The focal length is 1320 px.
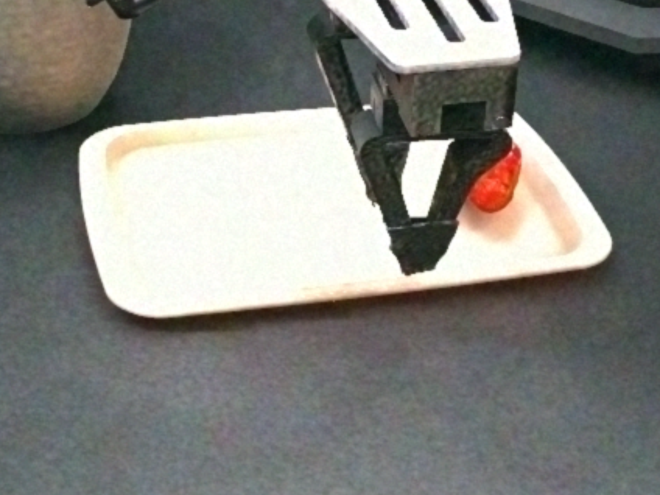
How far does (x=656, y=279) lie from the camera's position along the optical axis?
0.576 metres

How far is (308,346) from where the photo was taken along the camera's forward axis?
52.5cm

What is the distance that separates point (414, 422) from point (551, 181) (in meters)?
0.173

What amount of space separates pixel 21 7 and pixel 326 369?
21.7 cm

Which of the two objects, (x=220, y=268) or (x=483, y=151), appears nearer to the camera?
(x=483, y=151)

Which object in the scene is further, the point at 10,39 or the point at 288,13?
the point at 288,13

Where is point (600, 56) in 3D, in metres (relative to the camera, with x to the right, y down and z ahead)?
(0.157, -0.111, 0.760)

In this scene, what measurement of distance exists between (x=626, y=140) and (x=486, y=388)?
0.222m

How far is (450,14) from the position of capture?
16.90 inches

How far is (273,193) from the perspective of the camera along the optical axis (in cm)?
61.2

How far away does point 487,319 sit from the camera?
21.47 inches

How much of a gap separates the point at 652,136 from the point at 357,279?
213mm

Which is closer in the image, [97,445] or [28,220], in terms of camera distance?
[97,445]

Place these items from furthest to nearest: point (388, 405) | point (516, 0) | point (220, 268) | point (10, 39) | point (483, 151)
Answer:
point (516, 0) → point (10, 39) → point (220, 268) → point (388, 405) → point (483, 151)

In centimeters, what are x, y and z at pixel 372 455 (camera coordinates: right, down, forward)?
(1.6, 7.5, 47.5)

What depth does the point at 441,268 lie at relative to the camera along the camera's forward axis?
56.9cm

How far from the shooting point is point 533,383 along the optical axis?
513mm

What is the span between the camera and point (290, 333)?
0.531 meters

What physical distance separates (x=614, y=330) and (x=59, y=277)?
0.762 feet

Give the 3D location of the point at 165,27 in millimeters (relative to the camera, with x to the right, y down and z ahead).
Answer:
(-93, -125, 756)

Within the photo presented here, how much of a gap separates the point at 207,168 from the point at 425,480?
221 millimetres

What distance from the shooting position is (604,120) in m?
0.694

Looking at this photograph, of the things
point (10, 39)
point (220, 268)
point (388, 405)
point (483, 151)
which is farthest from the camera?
point (10, 39)
